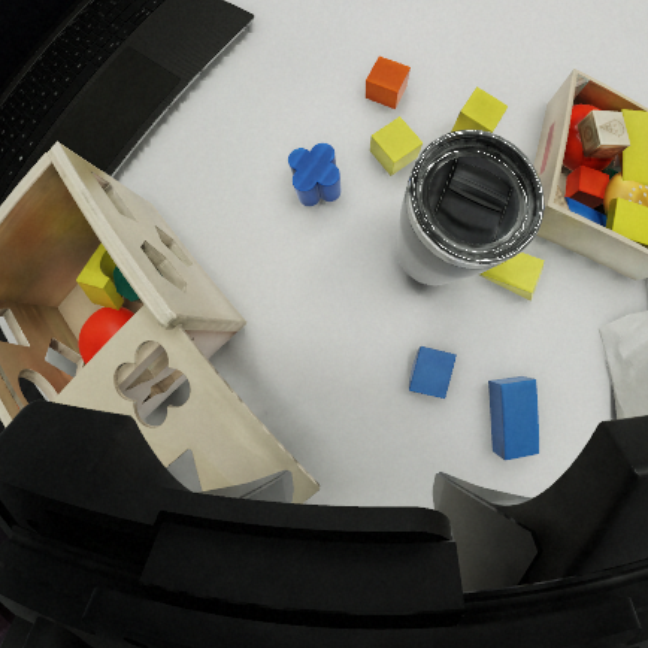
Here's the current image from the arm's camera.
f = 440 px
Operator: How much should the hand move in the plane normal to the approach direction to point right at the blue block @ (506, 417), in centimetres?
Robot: 10.7 centimetres to the right and 8.7 centimetres down.
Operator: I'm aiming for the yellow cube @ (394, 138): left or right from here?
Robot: Right.
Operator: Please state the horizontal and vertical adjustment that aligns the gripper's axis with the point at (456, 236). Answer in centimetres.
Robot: 4.3 centimetres to the right and 6.3 centimetres up.
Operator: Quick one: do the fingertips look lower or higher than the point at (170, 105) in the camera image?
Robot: Lower.
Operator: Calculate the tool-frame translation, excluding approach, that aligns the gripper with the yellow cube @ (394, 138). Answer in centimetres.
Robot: 2.0 centimetres to the right and 9.4 centimetres up.
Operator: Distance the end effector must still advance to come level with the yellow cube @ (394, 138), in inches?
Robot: Around 9.4 inches.
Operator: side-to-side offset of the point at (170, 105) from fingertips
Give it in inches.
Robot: 7.1 inches to the left.
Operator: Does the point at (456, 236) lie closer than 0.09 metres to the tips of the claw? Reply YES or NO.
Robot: NO.
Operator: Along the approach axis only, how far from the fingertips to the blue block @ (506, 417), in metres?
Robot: Around 0.129 metres.
